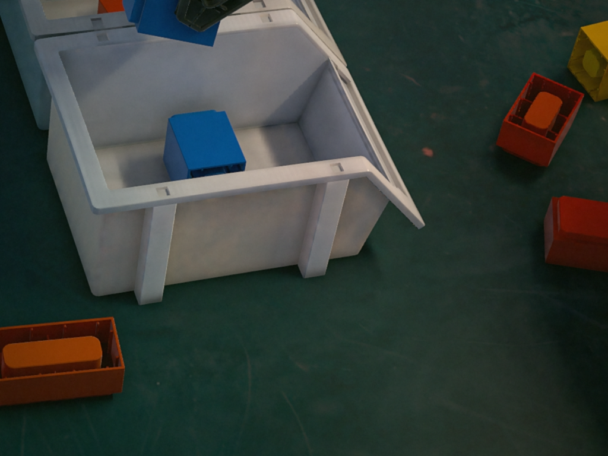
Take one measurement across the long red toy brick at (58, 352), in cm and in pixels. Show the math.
Real span ≈ 3.7 cm
Edges: (56, 322), (63, 399)
Span in pixels = √((63 − 56)² + (399 − 322)²) = 77 px
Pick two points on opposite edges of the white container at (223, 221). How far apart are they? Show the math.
Real span ≈ 17.5 cm
Edges: (53, 177), (375, 125)
Span in pixels = √((375 − 53)² + (177 − 125)²) = 326 px
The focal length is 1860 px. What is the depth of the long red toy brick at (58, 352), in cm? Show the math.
Distance = focal length × real span ÷ span in pixels = 1860 × 3.7 ÷ 77 = 89.4 cm
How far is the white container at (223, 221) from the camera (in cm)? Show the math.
Distance = focal length × real span ÷ span in pixels = 1860 × 17.5 ÷ 326 = 99.8 cm
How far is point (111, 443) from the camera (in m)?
0.879
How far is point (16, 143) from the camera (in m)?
1.002
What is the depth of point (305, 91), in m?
1.024
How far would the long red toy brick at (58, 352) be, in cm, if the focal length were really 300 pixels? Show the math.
Distance = focal length × real span ÷ span in pixels = 300 × 3.7 ÷ 77 = 14.4 cm
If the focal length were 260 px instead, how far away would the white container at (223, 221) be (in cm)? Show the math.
Distance = focal length × real span ÷ span in pixels = 260 × 17.5 ÷ 326 = 14.0 cm
